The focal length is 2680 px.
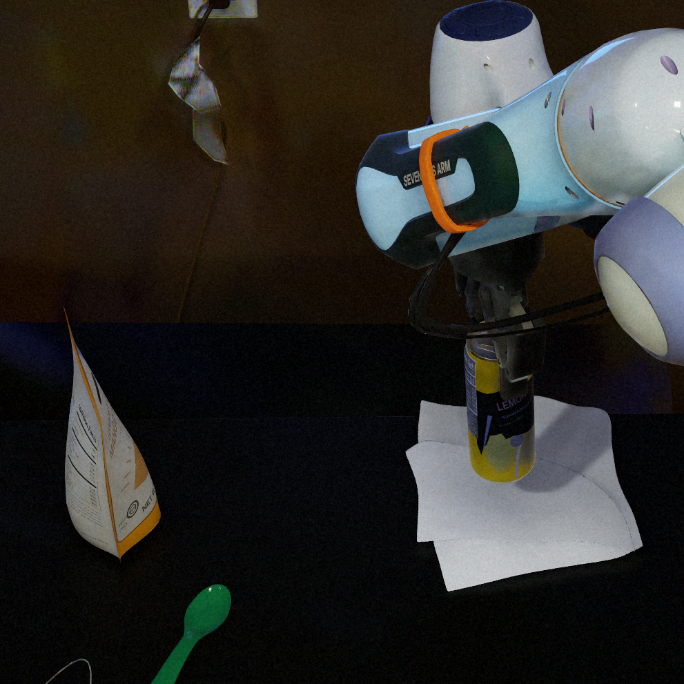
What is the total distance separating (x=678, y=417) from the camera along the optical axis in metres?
2.369

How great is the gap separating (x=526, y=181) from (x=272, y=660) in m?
0.604

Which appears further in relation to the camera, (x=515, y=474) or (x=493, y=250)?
(x=515, y=474)

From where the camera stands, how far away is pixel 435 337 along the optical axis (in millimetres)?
2880

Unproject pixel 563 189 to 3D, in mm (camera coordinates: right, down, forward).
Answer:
(141, -97, 1709)

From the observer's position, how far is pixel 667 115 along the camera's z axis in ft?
5.209

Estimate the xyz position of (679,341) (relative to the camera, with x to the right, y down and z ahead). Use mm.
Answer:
(193, 0, 1531)

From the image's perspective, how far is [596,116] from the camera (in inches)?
63.89

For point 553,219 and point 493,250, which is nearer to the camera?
point 553,219

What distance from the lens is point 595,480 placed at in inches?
90.82

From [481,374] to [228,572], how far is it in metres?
0.280

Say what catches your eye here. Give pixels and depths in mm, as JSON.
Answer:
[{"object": "green spoon", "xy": [210, 606], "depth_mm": 2220}, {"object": "pouch", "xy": [106, 494], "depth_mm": 2193}]

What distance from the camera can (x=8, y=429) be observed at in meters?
2.386

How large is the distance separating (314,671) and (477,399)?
25.7 centimetres

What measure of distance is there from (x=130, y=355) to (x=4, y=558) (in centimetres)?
63.1

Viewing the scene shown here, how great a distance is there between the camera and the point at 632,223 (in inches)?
60.45

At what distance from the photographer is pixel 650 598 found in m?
2.214

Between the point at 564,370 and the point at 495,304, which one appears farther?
the point at 564,370
